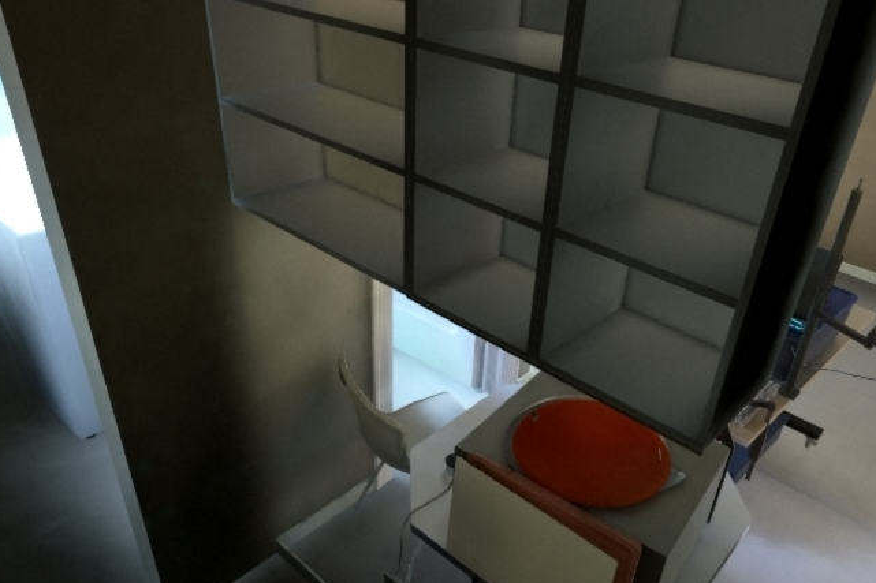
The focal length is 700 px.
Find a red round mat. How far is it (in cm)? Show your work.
Position in the image: (612, 458)
Edge pixels: (523, 419), (657, 491)
Size in pixels = √((657 - 523)² + (491 - 419)²) = 152 px
Real size ≈ 37.4 cm
Depth = focal length × real size / size in pixels = 700 × 37.4 / 152 = 172.2 cm
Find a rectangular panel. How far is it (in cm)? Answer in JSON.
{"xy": [578, 572], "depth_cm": 150.3}
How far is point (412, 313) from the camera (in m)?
3.63
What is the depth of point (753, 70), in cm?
116.3
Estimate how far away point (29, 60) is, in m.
1.41
